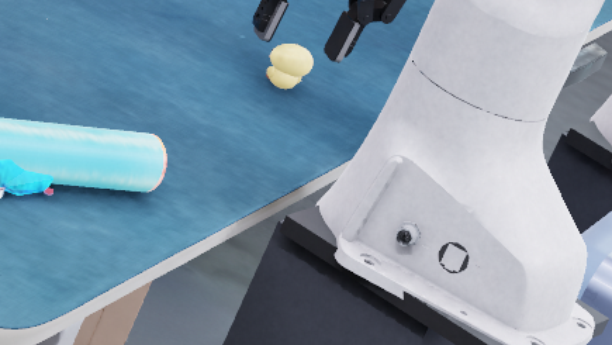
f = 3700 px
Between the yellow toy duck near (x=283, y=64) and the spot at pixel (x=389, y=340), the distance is 0.34 m.
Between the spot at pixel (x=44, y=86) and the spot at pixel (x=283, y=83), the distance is 0.26 m.
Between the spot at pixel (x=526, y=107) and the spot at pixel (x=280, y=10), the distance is 0.33 m.
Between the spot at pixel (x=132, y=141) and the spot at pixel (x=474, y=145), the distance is 0.25 m.
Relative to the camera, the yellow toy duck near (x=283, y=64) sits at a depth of 2.93 m.
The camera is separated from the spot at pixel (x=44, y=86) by 2.75 m.
